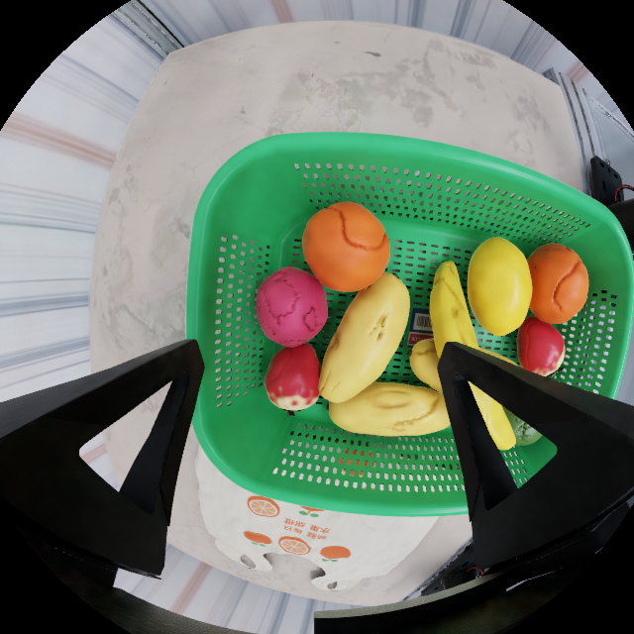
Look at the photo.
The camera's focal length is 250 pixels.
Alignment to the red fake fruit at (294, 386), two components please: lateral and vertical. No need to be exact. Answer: 2cm left, then 9cm down
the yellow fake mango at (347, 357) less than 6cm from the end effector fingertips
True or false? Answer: false
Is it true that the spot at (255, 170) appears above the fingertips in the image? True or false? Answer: true
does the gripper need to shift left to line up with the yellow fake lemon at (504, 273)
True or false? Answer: false
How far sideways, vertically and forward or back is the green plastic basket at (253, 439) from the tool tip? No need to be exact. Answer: 6cm left, then 14cm down, then 6cm forward
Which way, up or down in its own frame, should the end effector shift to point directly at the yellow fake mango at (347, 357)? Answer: down
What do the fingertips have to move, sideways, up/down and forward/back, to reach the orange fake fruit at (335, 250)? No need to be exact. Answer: 1cm right, then 1cm up, then 10cm forward
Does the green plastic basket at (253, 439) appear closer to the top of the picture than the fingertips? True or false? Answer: false
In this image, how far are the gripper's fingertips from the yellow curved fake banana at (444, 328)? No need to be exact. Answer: roughly 12cm
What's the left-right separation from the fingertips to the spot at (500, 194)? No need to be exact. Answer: 13cm right
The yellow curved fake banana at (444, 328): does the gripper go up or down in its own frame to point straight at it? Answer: down
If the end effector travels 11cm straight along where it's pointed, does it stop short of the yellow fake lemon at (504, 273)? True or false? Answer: false
